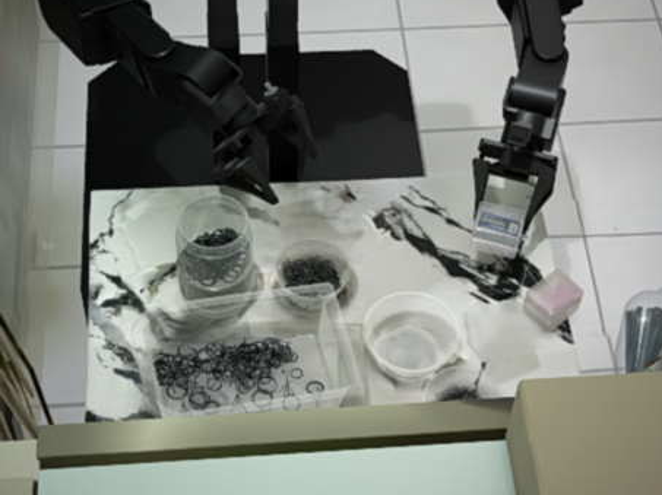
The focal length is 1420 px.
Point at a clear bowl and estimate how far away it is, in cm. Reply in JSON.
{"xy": [423, 338], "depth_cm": 178.4}
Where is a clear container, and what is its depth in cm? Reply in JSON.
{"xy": [202, 265], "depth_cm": 169.4}
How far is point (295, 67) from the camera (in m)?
2.29
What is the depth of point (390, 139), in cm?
260.9
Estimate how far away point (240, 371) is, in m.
1.72
